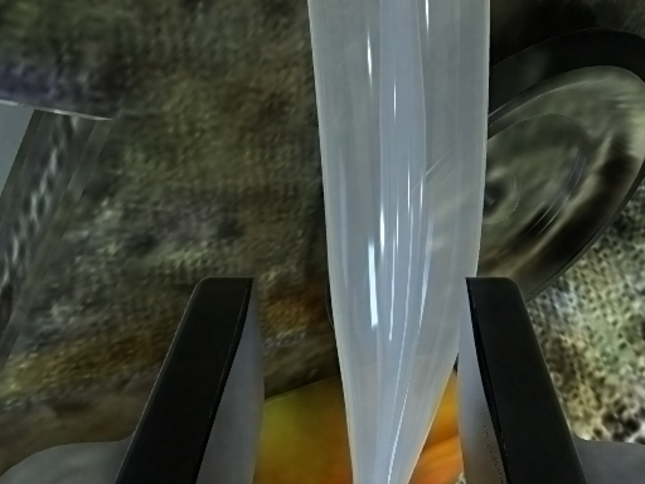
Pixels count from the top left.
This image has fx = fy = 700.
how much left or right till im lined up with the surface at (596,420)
5.7 cm right, approximately.
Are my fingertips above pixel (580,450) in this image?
Yes.
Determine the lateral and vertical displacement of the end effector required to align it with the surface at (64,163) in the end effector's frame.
Needs 4.1 cm left and 2.0 cm up to point at the surface at (64,163).
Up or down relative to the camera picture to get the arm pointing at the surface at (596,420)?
Direction: down.
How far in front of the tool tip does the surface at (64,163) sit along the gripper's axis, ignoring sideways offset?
1.2 cm from the fingertips.
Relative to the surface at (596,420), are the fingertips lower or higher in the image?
The fingertips are higher in the image.
